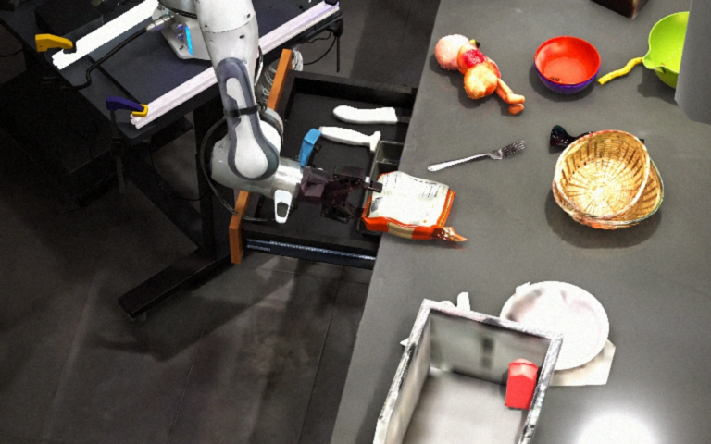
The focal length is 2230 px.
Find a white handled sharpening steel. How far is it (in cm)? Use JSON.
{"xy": [335, 132], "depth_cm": 478.0}
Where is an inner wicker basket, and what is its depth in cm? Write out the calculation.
Location: (615, 181)
Opposite edges: (554, 175), (647, 175)
Size in pixels = 647 − 554 = 93 px
Real size ≈ 18.9 cm
Distance = focal length × real size ÷ size in pixels = 2230 × 18.9 ÷ 93 = 453.2 cm
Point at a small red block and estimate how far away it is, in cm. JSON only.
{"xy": [521, 395], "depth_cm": 414.9}
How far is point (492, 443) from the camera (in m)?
4.155
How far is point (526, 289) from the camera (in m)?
4.344
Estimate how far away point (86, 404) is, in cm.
532.3
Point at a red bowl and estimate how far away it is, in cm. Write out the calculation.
Location: (561, 56)
Opposite edges: (535, 61), (600, 61)
Size in pixels = 600 − 535 = 65 px
Real size ≈ 13.8 cm
Distance = focal length × real size ÷ size in pixels = 2230 × 13.8 ÷ 65 = 473.4 cm
